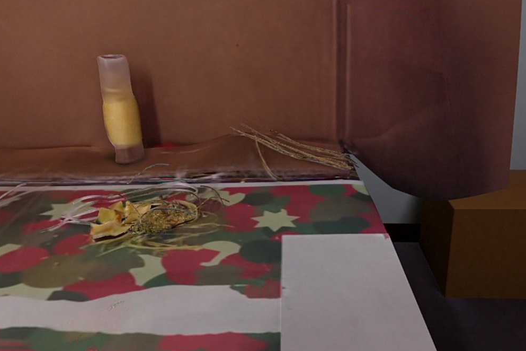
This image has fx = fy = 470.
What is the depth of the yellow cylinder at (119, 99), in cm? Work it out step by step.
Physical size ≈ 12.0 cm
Edge pixels: (114, 54), (127, 163)
Apparent size = sqrt((127 - 114)^2 + (163 - 54)^2) = 110 px
Distance from the camera = focal length * physical size / apparent size = 470 * 12.0 / 110 = 51.3 cm
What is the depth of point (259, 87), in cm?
55.8
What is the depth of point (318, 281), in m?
0.31
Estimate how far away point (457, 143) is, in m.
0.50
